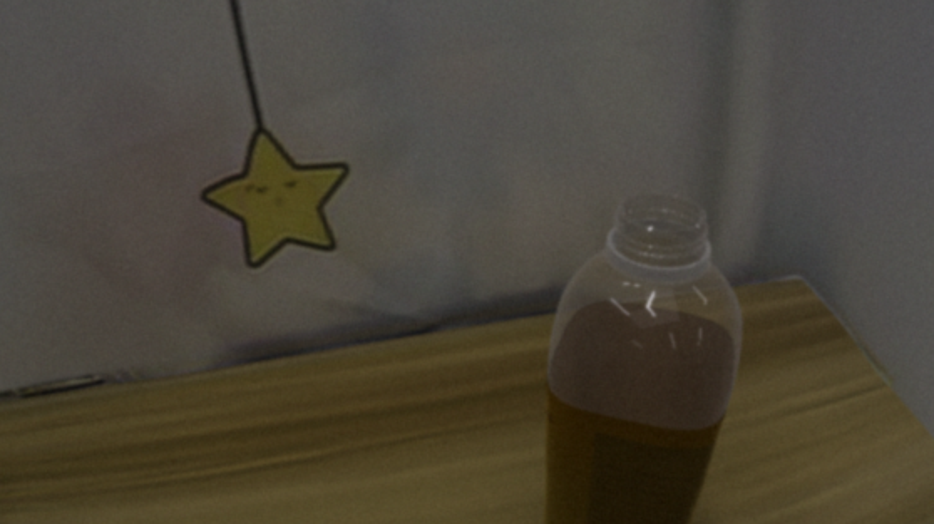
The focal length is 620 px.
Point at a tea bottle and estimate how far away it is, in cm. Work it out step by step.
Position in the image: (618, 516)
Opposite edges: (547, 378), (721, 421)
Apparent size = √((721 − 547)² + (421 − 378)²) = 179 px
Real size ≈ 5.2 cm
Distance from the camera = focal length × real size ÷ apparent size = 620 × 5.2 ÷ 179 = 18.0 cm
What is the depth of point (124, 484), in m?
0.307
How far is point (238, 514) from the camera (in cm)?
29.2
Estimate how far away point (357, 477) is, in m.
0.310
